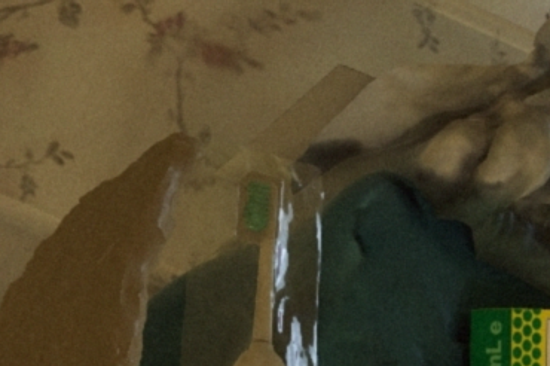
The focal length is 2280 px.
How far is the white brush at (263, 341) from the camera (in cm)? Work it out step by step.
Physical size: about 5.6 cm
Endpoints: (181, 337), (316, 344)
Size in pixels = sqrt((316 - 181)^2 + (344 - 337)^2) = 135 px
Distance = focal length * physical size / size in pixels = 2280 * 5.6 / 135 = 94.6 cm
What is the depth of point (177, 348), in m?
1.021
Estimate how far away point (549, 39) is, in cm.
95.4
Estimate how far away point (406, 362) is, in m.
0.923
